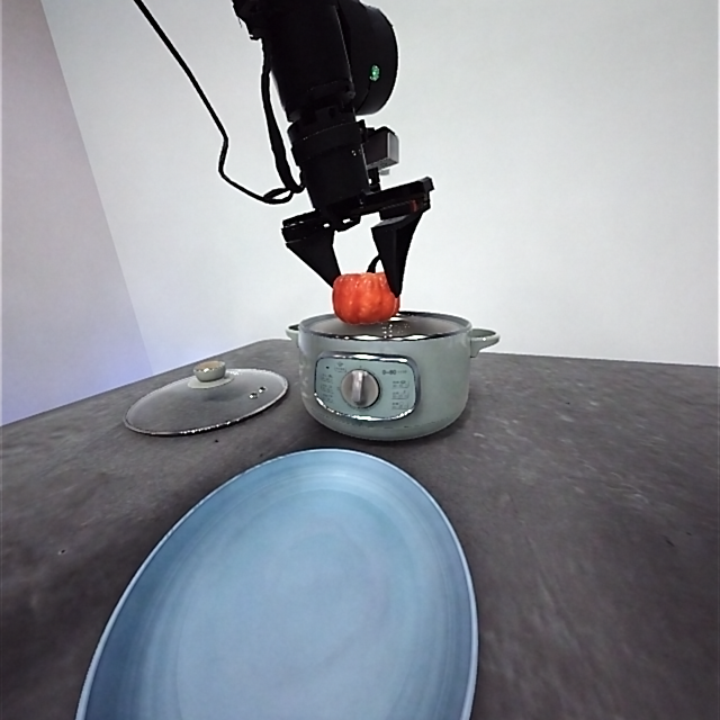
**Question:** What's the camera's distance to the clear lid at [218, 399] (cm)? Just the number.
**Answer:** 36.1

**Question:** How much farther into the scene does the spot at [81, 117] lie than the spot at [164, 503] (cm)? Just the number.
**Answer:** 61.8

**Question:** What's the range from the camera to the spot at [90, 390] (cm)? Just the number.
**Answer:** 93.7

**Question:** From the camera, how far is the green pot at [408, 396] (cm)? Just the number.
**Answer:** 24.5

**Question:** How far into the scene is the spot at [683, 447], counting from the camera (cm)? Just the number.
**Answer:** 28.1

**Question:** Calculate the distance from the clear lid at [218, 399] to the pumpkin at [371, 296]. Answer in cm. Just the number.
**Answer:** 28.0

**Question:** Is it the case that the spot at [462, 323] is closer to the camera than the pumpkin at [371, 296]?
**Answer:** no

**Question:** Tell me the distance between the camera and the spot at [495, 461]. Answer in cm. Just the number.
**Answer:** 26.4

